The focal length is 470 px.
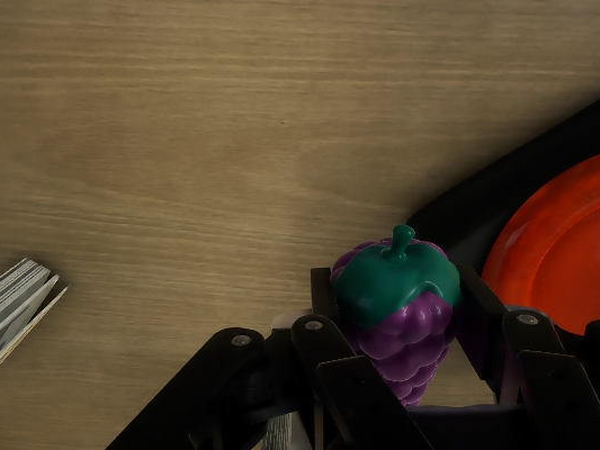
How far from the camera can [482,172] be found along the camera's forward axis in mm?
277

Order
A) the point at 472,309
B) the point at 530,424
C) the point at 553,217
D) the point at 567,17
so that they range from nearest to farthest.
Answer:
the point at 530,424 < the point at 472,309 < the point at 553,217 < the point at 567,17

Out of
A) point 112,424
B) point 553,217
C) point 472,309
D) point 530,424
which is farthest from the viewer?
point 112,424

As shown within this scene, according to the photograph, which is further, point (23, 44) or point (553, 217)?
point (23, 44)

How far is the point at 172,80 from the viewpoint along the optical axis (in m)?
0.273

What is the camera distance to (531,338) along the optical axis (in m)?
0.113

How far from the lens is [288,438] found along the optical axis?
253mm

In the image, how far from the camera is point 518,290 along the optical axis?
0.228 meters

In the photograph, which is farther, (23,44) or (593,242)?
(23,44)

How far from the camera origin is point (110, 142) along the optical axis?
28.5cm

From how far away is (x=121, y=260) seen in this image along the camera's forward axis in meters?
0.312

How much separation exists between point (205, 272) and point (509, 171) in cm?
19.6

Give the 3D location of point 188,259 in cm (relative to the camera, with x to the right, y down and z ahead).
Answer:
(-7.3, 2.3, 31.1)

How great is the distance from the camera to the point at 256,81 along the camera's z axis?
27.2cm

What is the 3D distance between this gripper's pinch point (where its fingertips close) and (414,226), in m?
0.119

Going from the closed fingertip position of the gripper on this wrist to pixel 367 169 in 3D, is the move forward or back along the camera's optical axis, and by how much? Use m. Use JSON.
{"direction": "forward", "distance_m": 0.120}

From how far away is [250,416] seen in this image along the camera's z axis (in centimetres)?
11.6

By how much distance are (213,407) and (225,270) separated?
0.718ft

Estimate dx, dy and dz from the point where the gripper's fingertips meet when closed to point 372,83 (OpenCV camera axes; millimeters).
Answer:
(10, -105, 102)

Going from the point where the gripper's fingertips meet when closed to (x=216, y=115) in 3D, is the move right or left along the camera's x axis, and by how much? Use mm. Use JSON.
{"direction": "left", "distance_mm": 81}

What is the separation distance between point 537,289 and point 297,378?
17.0cm

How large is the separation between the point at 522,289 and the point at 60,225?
275 mm

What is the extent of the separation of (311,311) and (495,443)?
0.220ft

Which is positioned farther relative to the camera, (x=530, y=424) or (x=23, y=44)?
(x=23, y=44)

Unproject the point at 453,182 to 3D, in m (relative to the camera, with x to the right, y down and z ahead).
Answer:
(0.095, -0.026, 0.291)

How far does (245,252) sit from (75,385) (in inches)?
6.60

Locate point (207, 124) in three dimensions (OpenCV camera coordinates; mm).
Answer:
(-55, -60, 281)
